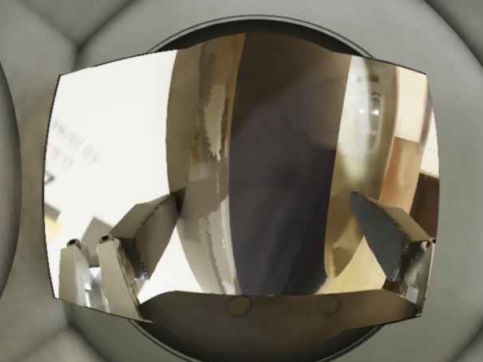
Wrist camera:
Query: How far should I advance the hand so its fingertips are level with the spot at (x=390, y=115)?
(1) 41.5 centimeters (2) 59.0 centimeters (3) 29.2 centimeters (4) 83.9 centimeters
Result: (3) 29.2 centimeters
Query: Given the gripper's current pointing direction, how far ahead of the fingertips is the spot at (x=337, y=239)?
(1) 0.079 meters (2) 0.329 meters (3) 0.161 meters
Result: (3) 0.161 meters
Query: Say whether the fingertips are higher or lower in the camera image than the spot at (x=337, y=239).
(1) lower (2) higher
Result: (2) higher
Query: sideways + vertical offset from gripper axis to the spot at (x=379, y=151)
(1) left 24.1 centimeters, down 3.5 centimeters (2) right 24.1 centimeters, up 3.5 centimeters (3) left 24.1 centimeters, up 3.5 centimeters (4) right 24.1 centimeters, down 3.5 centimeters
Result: (4) right 24.1 centimeters, down 3.5 centimeters
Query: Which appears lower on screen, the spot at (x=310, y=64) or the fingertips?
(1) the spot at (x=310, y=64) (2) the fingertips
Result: (2) the fingertips
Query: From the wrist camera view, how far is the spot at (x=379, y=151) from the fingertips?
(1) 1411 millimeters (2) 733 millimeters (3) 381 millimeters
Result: (3) 381 millimeters
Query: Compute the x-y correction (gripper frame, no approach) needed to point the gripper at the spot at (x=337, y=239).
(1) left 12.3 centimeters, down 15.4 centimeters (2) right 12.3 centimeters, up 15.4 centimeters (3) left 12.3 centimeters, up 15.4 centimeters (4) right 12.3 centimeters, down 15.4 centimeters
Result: (4) right 12.3 centimeters, down 15.4 centimeters
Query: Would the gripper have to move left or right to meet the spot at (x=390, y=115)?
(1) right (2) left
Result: (1) right
